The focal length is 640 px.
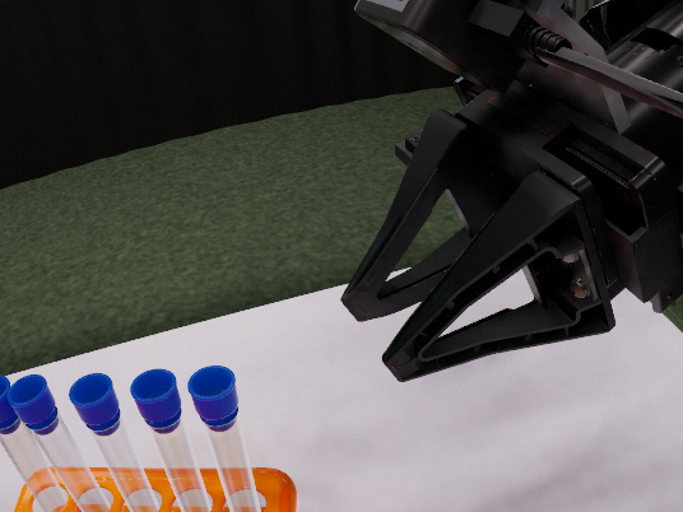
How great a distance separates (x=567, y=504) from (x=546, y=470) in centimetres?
2.3

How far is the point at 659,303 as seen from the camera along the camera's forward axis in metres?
0.205

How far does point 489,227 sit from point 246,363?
220mm

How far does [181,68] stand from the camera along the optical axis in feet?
6.530

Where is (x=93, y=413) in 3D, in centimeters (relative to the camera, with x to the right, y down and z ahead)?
(-8.3, 5.2, 20.0)

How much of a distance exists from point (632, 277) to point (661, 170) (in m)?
0.039

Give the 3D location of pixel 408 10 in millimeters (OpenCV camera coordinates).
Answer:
(19, -67, 168)

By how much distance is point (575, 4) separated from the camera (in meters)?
1.245

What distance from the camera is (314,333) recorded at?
1.304 feet

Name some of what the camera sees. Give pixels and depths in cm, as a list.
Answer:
- clear test tube [65, 469]: 22.1 cm

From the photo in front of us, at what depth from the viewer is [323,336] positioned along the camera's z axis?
39.4cm

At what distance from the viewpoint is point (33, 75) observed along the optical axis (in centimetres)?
183.2

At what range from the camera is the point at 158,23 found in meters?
1.896

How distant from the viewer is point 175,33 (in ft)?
6.303

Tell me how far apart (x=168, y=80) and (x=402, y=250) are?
195.1 cm
